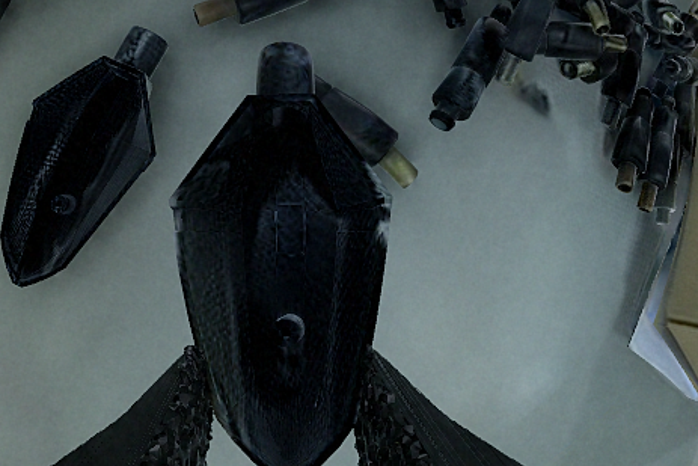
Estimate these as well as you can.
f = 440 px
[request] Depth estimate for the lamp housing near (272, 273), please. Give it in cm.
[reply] approx. 11.1 cm
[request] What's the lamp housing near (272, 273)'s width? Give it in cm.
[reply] approx. 4.6 cm
